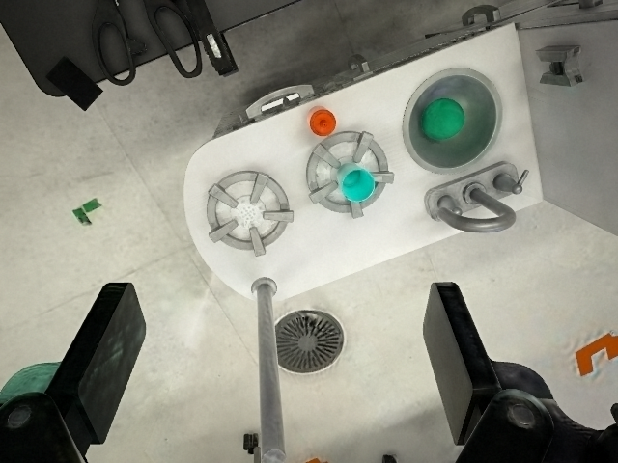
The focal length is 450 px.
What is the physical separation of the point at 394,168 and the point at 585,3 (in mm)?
324

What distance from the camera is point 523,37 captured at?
66.2 cm

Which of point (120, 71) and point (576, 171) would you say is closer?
point (120, 71)

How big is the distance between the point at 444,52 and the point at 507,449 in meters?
0.69

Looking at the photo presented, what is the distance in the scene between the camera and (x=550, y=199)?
29.90 inches

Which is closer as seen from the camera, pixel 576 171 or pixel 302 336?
pixel 576 171

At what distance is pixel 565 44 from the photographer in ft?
1.91

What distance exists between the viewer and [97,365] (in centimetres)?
10.6

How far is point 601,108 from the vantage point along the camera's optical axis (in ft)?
1.84

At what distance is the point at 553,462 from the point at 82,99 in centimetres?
43.3

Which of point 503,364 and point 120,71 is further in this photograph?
point 120,71

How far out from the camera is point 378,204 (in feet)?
2.45

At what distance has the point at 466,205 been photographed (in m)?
0.75

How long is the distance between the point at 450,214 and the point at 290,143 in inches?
10.33

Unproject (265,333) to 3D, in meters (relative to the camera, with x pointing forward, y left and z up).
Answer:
(0.631, 0.062, -0.144)

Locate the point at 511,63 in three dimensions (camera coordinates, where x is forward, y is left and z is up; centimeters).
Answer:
(68.9, -31.1, 25.9)

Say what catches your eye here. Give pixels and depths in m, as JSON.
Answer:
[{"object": "sink faucet", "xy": [510, 218], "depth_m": 0.608}, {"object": "green ball", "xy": [440, 118], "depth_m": 0.709}, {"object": "faucet handle", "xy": [501, 185], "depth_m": 0.720}, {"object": "teal cup", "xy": [358, 186], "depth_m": 0.696}]

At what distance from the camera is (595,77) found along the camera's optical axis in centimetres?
55.1
